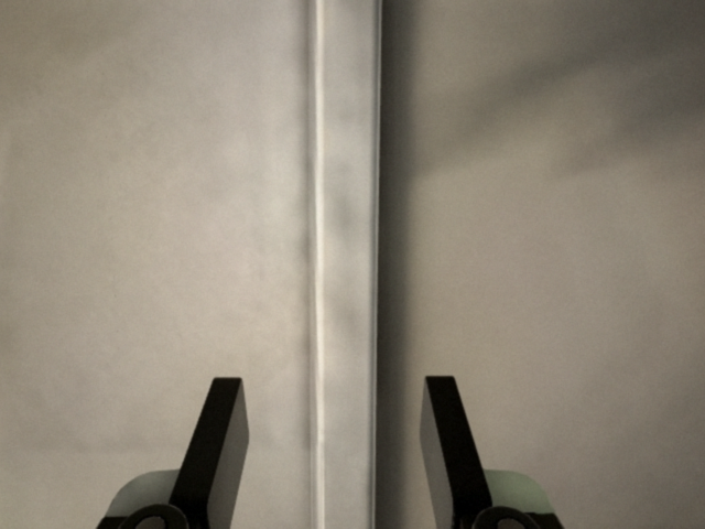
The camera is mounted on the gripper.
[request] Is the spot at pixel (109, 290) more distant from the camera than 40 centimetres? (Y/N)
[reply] N
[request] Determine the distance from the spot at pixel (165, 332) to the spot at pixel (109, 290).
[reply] roughly 2.6 centimetres
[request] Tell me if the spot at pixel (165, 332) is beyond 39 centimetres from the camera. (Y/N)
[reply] N
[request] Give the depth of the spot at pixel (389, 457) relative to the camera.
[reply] roughly 20.3 centimetres
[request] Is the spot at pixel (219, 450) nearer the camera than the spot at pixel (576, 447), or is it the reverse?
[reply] the spot at pixel (219, 450)
